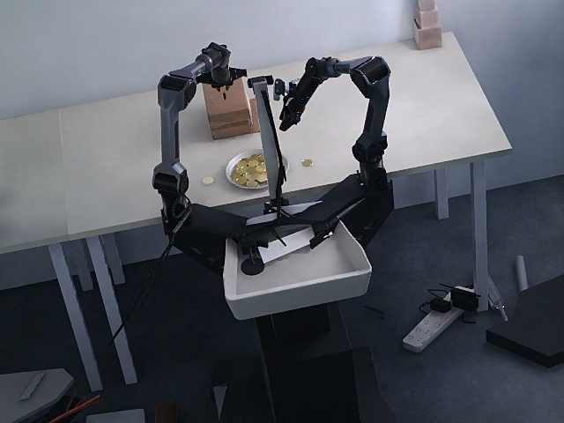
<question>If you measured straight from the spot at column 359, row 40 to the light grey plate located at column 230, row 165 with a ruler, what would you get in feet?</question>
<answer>Roughly 2.5 feet.</answer>
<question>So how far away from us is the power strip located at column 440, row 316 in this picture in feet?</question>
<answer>Estimated at 15.2 feet.</answer>
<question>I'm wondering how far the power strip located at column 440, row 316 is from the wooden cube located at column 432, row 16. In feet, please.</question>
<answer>Straight line: 3.4 feet.</answer>
